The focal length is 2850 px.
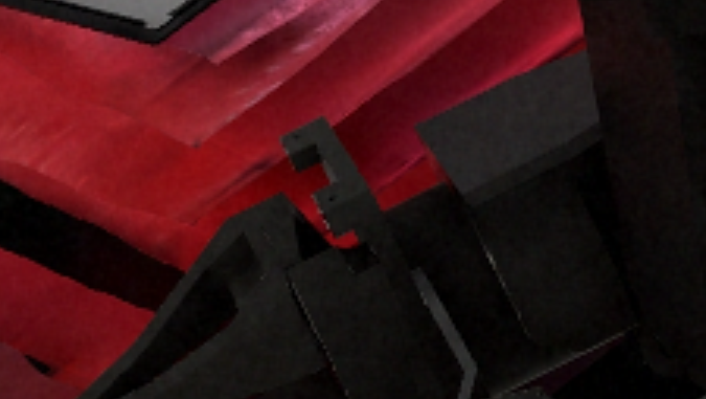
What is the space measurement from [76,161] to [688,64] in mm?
318

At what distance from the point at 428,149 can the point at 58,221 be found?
0.379 m

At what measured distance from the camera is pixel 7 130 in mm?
906

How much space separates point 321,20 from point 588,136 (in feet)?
0.462

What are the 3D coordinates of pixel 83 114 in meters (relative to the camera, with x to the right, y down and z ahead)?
(-0.084, -0.026, 0.888)

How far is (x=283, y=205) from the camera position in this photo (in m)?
0.749

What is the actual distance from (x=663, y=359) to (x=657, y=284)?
2.16 inches

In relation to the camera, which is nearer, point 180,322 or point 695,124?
point 695,124

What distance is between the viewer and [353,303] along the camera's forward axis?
701 mm

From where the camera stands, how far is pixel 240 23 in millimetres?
822

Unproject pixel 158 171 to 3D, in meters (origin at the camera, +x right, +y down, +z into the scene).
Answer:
(-0.057, -0.008, 0.831)

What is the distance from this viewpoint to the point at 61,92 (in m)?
0.910

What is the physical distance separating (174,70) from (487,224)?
0.165 m

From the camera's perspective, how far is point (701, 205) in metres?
0.624

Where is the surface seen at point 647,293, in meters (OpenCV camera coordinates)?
(0.072, 0.023, 0.695)

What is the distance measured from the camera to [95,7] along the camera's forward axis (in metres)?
0.871

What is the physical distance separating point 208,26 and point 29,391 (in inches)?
4.78

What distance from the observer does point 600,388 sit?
86.2cm

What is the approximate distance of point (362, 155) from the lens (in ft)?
2.760

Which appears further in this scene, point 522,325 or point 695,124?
point 522,325
